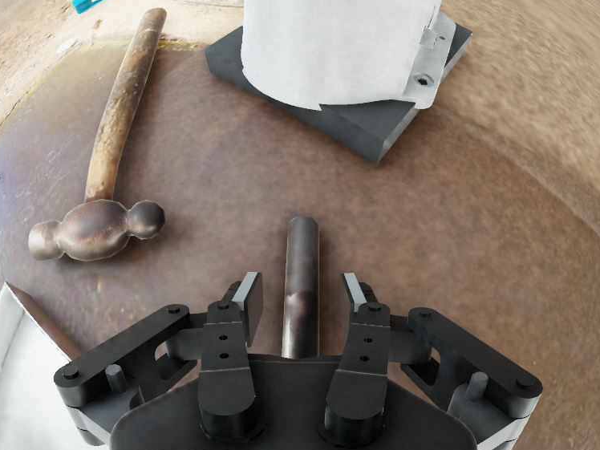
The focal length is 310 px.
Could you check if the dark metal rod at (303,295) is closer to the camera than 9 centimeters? no
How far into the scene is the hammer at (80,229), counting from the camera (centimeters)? 15.7
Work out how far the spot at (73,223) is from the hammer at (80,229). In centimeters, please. 0.8
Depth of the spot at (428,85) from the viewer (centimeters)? 20.2
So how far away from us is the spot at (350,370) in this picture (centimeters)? 6.8
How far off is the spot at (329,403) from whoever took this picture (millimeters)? 54
